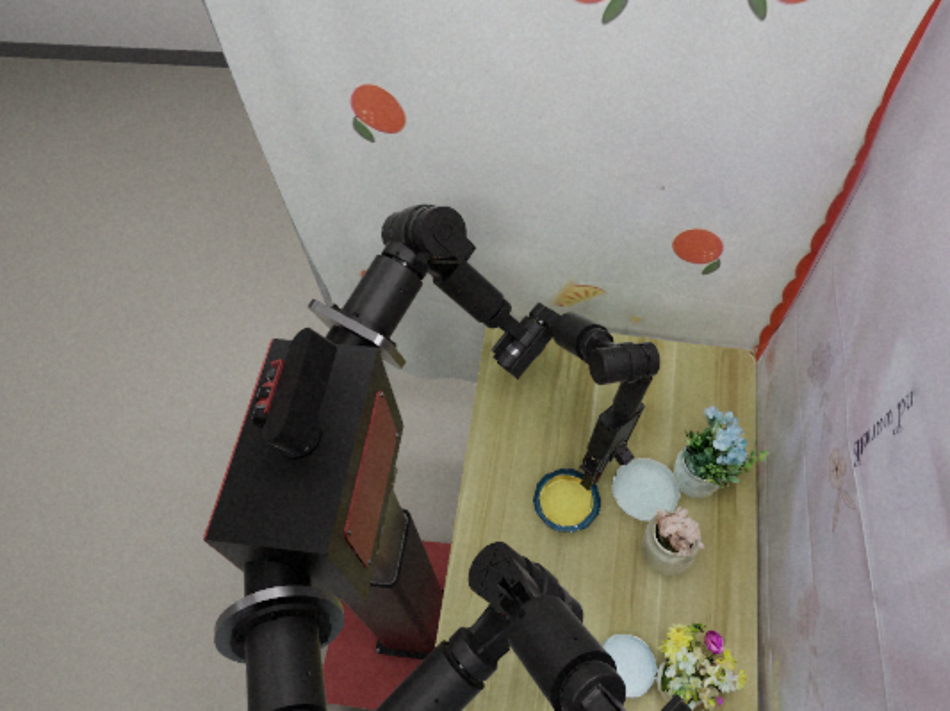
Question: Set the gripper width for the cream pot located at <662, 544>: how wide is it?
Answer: 0.10 meters.

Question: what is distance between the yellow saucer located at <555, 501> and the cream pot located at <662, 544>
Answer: 0.24 meters.

